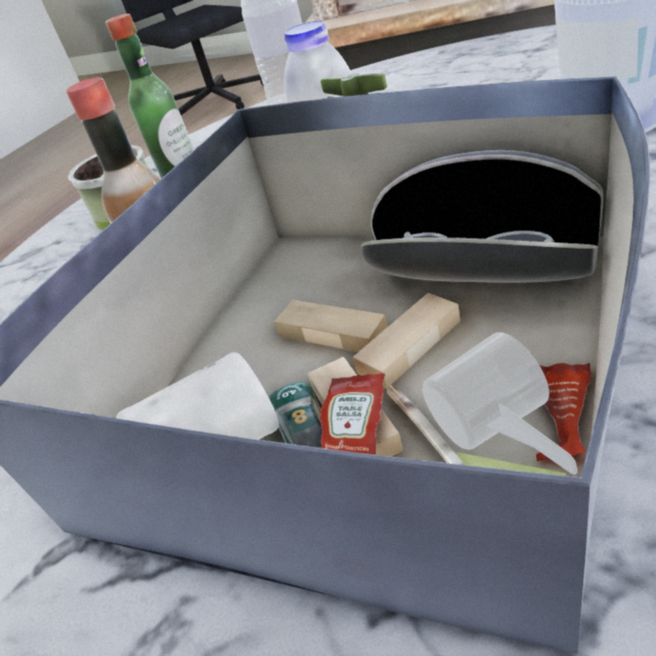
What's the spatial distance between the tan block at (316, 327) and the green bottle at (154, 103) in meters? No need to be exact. 0.39 m
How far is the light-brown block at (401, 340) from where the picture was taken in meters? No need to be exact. 0.38 m
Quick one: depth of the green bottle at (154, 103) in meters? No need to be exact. 0.66 m
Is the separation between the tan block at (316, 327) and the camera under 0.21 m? no
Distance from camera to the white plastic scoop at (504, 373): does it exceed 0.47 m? no
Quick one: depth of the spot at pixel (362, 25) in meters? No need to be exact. 0.90 m
